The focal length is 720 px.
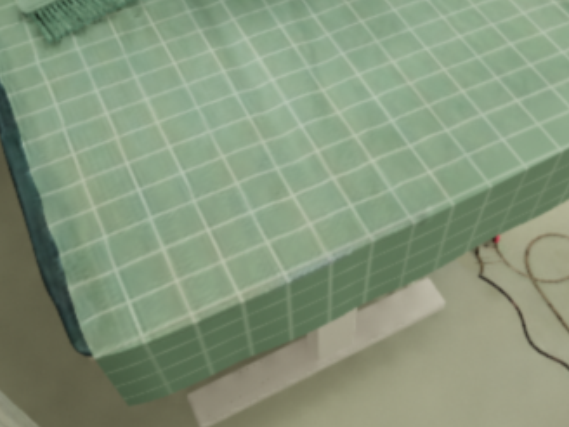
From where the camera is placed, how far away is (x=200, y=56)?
34.70 inches

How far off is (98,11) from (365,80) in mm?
358

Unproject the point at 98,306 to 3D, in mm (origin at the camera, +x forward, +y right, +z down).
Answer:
(706, -179, 89)

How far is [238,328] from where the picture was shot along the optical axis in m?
0.750

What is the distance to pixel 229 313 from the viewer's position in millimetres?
709

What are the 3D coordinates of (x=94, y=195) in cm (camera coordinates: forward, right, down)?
(77.6, -20.2, -2.0)

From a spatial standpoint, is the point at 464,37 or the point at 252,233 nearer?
the point at 252,233

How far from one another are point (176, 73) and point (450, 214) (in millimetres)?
367

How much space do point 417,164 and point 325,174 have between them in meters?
0.102

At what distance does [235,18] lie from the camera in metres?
0.916

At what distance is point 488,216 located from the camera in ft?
2.709

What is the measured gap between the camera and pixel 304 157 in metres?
0.792

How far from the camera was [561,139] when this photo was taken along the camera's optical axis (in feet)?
2.590

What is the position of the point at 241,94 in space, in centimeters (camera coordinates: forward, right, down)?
(84.5, -5.0, -14.0)

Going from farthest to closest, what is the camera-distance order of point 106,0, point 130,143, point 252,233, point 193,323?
point 106,0 > point 130,143 > point 252,233 > point 193,323

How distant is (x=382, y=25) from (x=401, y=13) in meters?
0.034

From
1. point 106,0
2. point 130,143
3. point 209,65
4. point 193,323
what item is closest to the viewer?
point 193,323

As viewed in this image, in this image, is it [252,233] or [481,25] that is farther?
[481,25]

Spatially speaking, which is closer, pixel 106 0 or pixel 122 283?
pixel 122 283

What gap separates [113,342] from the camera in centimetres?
68.5

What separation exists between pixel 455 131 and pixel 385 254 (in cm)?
16.5

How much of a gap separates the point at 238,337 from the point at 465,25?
480mm

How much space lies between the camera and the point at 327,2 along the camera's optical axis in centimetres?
92.5
